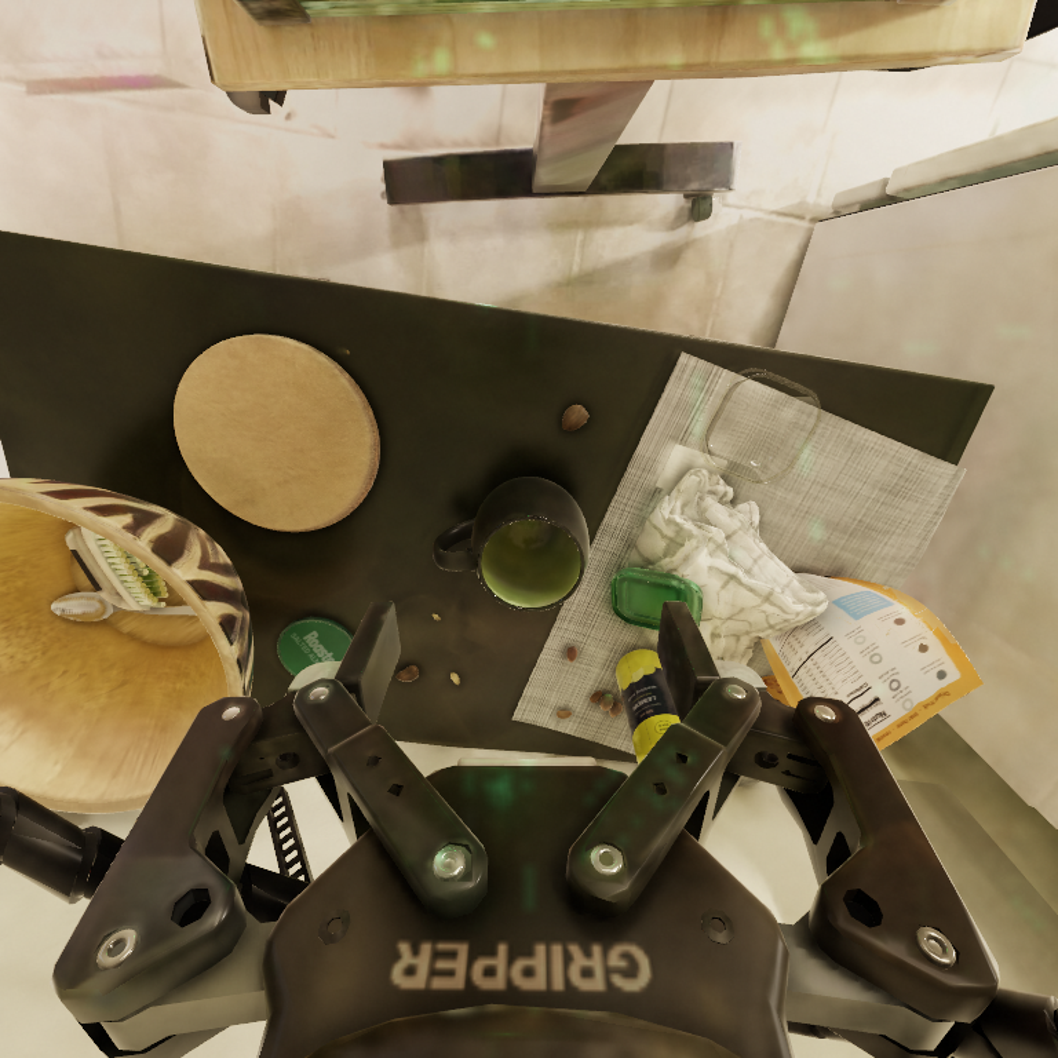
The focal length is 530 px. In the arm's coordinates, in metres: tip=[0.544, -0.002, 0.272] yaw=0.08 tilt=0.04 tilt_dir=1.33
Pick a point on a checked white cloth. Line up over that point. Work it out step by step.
Checked white cloth: pixel (741, 591)
Spot straight below the gripper: (523, 410)
Offset right in the image ≈ 0.201 m
Offset up in the image ≈ -0.153 m
Image right, in the arm's axes = (cos(yaw), sin(yaw)) = (cos(0.08), sin(0.08)) = (0.997, 0.080)
Image up, in the arm's axes = (-sin(yaw), cos(yaw)) = (-0.080, 0.997)
Move = offset right · image right + offset up · image up = 0.201 · (0.997, 0.080) + (-0.153) · (-0.080, 0.997) = (0.213, -0.136) m
Goal = tip + move = (0.544, -0.002) + (0.213, -0.136) = (0.757, -0.138) m
Distance to move = √(0.213² + (-0.136)²) = 0.253 m
Already lined up (within 0.02 m)? 0.253 ≥ 0.02, so no
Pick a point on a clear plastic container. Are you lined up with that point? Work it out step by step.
Clear plastic container: pixel (747, 445)
Spot straight below the gripper: (523, 410)
Offset right in the image ≈ 0.211 m
Offset up in the image ≈ -0.033 m
Image right, in the arm's axes = (cos(yaw), sin(yaw)) = (cos(0.08), sin(0.08)) = (0.997, 0.080)
Image up, in the arm's axes = (-sin(yaw), cos(yaw)) = (-0.080, 0.997)
Move = offset right · image right + offset up · image up = 0.211 · (0.997, 0.080) + (-0.033) · (-0.080, 0.997) = (0.213, -0.016) m
Goal = tip + move = (0.544, -0.002) + (0.213, -0.016) = (0.757, -0.018) m
Distance to move = √(0.213² + (-0.016)²) = 0.214 m
Lined up (within 0.02 m)? 0.214 ≥ 0.02, so no
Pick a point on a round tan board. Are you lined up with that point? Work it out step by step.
Round tan board: pixel (251, 400)
Spot straight below the gripper: (523, 410)
Offset right in the image ≈ -0.241 m
Offset up in the image ≈ 0.010 m
Image right, in the arm's axes = (cos(yaw), sin(yaw)) = (cos(0.08), sin(0.08)) = (0.997, 0.080)
Image up, in the arm's axes = (-sin(yaw), cos(yaw)) = (-0.080, 0.997)
Move = offset right · image right + offset up · image up = -0.241 · (0.997, 0.080) + 0.010 · (-0.080, 0.997) = (-0.241, -0.009) m
Goal = tip + move = (0.544, -0.002) + (-0.241, -0.009) = (0.303, -0.011) m
Distance to move = √((-0.241)² + (-0.009)²) = 0.241 m
Lined up (within 0.02 m)? 0.241 ≥ 0.02, so no
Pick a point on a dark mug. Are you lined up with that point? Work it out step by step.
Dark mug: pixel (513, 535)
Spot straight below the gripper: (523, 410)
Offset right in the image ≈ -0.010 m
Offset up in the image ≈ -0.122 m
Image right, in the arm's axes = (cos(yaw), sin(yaw)) = (cos(0.08), sin(0.08)) = (0.997, 0.080)
Image up, in the arm's axes = (-sin(yaw), cos(yaw)) = (-0.080, 0.997)
Move = offset right · image right + offset up · image up = -0.010 · (0.997, 0.080) + (-0.122) · (-0.080, 0.997) = (0.000, -0.122) m
Goal = tip + move = (0.544, -0.002) + (0.000, -0.122) = (0.544, -0.124) m
Distance to move = √(0.000² + (-0.122)²) = 0.122 m
Lined up (within 0.02 m)? 0.122 ≥ 0.02, so no
